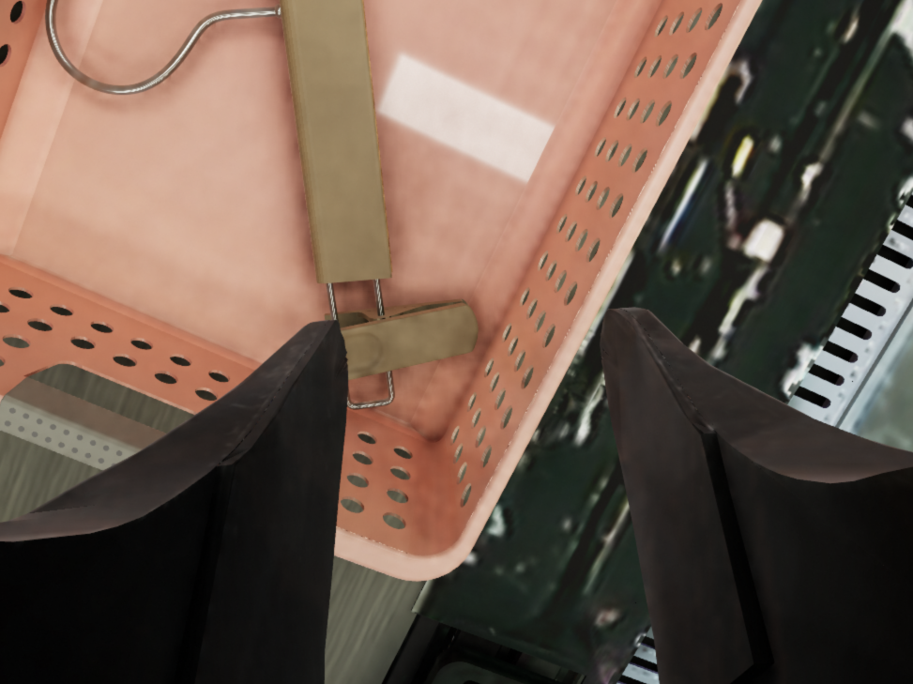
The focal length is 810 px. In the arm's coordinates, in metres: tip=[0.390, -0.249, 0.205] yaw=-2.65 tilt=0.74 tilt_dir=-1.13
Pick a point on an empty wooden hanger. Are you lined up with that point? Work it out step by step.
Empty wooden hanger: pixel (322, 66)
Where the gripper would land, going straight down: (453, 202)
Offset right in the image: about -0.041 m
Offset up in the image: about 0.051 m
Image right, in the arm's axes = (cos(yaw), sin(yaw)) = (cos(-2.65), sin(-2.65)) = (-0.882, -0.472)
Image up, in the arm's axes = (-sin(yaw), cos(yaw)) = (0.472, -0.882)
Move = offset right * image right + offset up * image up = -0.041 * (-0.882, -0.472) + 0.051 * (0.472, -0.882) = (0.060, -0.026) m
Target = tip + move = (0.390, -0.249) + (0.060, -0.026) = (0.450, -0.275) m
Length of the move = sqrt(0.060^2 + (-0.026)^2) = 0.065 m
Lined up (within 0.02 m)? 0.065 >= 0.02, so no
